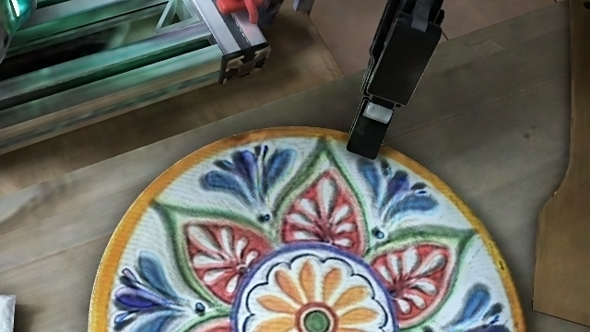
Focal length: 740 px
So which is further, point <348, 322> or point <88, 147>? Answer: point <88, 147>
Please give distance of point <193, 170> from point <73, 49>. Use cm. Digits only. Answer: 18.8
Range to point <73, 49>? Use cm. Digits only. Answer: 59.4
Looking at this photo, what's the depth of point <193, 170>? Use cm. Digits only. Answer: 47.8
is point <385, 196> further away than 35 cm from cam
True or false? Answer: true
Let me know the depth of point <23, 233>. Use cm. Digits only. Answer: 45.4
How far away from the viewer does point <415, 234> sit? Use cm. Digits only. Answer: 49.4
